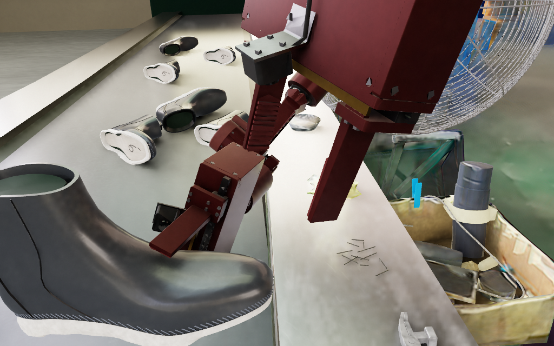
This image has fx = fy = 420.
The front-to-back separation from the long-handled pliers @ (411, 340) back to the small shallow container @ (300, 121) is 687 millimeters.
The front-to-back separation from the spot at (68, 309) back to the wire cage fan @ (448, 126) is 783 millimeters.
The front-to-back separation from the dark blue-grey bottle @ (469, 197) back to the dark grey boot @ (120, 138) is 244 millimeters.
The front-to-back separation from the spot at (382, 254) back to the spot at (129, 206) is 219 millimeters.
